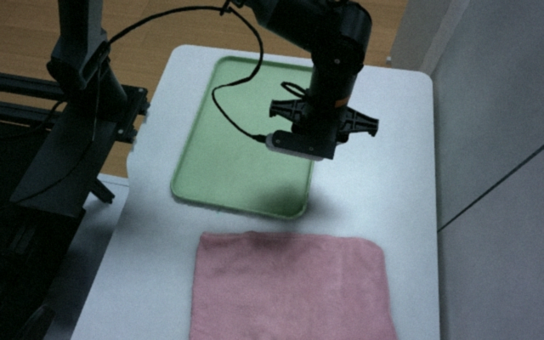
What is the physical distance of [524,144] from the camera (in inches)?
17.10

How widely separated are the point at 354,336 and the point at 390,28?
70.87 inches

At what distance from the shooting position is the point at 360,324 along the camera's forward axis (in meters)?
0.566

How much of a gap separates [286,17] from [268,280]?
41.5 cm

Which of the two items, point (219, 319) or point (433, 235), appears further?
point (433, 235)

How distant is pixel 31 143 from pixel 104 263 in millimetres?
308

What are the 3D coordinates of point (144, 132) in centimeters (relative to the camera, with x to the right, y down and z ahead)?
(-27.3, -8.1, 76.1)

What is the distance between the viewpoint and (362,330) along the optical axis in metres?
0.562

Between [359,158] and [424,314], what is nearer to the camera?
[424,314]

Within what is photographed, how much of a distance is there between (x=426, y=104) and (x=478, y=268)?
1.280 ft

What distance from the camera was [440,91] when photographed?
78.4 cm

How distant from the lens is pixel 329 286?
59.5cm

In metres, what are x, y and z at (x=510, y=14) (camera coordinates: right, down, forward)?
(0.350, -0.229, 0.524)

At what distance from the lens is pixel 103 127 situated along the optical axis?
68.2 centimetres

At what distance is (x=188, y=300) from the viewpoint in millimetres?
600

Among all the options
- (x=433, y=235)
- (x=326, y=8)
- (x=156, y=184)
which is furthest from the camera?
(x=156, y=184)

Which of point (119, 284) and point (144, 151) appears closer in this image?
point (119, 284)

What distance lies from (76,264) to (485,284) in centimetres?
102.5

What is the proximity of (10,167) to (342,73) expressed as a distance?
672 mm

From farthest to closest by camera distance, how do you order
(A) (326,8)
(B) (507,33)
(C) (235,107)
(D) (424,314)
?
1. (C) (235,107)
2. (D) (424,314)
3. (B) (507,33)
4. (A) (326,8)

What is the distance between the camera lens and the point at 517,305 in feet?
1.348

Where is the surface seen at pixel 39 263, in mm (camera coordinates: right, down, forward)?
(-617, 247, 947)

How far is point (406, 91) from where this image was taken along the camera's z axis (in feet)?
2.605
